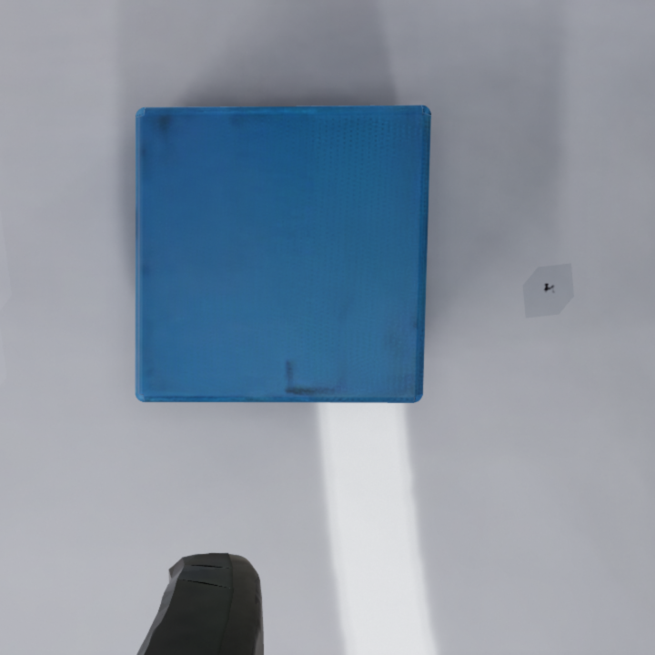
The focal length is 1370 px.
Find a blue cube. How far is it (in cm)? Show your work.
Location: (281, 220)
Endpoints: (282, 402), (283, 106)
Size in the image = sqrt((283 - 282)^2 + (402 - 106)^2) = 296 px
Physical size: about 5.0 cm
Distance = focal length * physical size / size in the image = 1370 * 5.0 / 296 = 23.1 cm
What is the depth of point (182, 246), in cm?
23.1
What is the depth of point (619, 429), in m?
0.282
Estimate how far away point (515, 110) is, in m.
0.274
